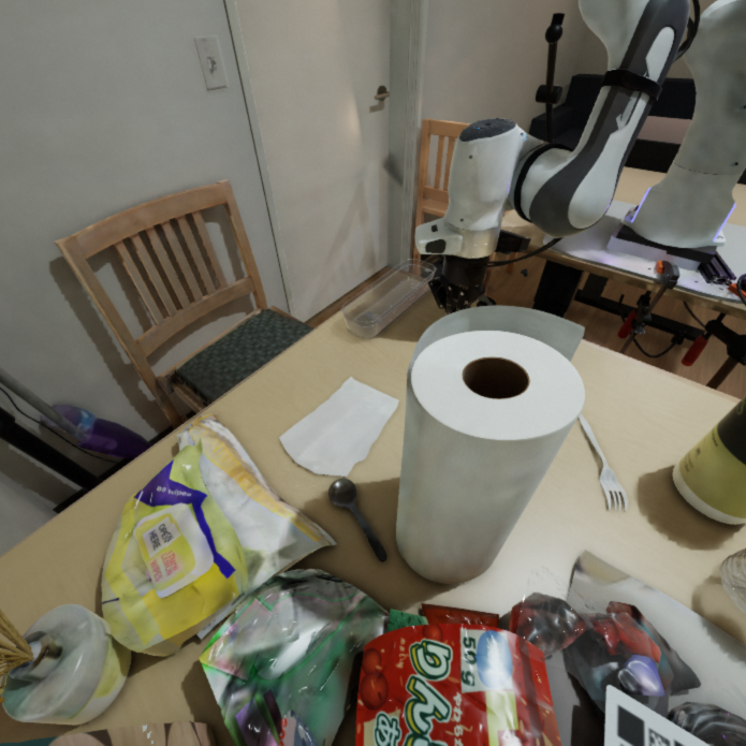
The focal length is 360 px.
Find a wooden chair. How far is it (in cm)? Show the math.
Pixel: (137, 351)
Opposite edges: (115, 335), (250, 247)
Size in the image = sqrt((250 - 115)^2 + (335 - 247)^2) = 161 px
Actual size: about 47.4 cm
Depth = focal length * actual size / size in the image = 360 * 47.4 / 161 = 106.0 cm
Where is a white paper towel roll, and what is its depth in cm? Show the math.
Pixel: (461, 468)
Opposite edges: (403, 439), (559, 450)
Size in the image = sqrt((559 - 403)^2 + (450 - 439)^2) = 156 px
Actual size: about 10.7 cm
Depth = focal length * actual size / size in the image = 360 * 10.7 / 156 = 24.7 cm
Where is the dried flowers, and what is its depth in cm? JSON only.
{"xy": [42, 688], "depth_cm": 28.8}
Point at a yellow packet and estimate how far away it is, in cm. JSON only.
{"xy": [174, 549], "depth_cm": 39.8}
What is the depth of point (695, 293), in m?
0.71
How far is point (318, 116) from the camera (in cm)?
147.6
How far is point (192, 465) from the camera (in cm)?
47.6
